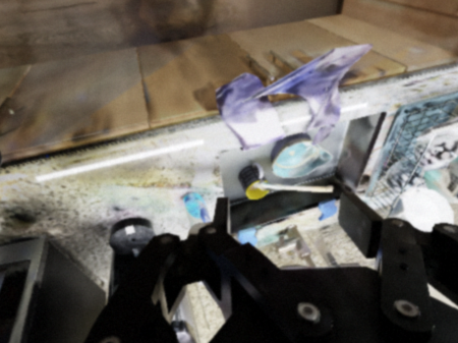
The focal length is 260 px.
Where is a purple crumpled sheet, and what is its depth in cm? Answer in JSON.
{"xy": [327, 67], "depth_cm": 70.9}
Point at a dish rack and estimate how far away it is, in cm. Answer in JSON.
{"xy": [406, 125], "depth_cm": 80.4}
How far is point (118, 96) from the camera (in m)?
0.769
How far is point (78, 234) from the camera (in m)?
0.669
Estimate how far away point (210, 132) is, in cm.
59.4
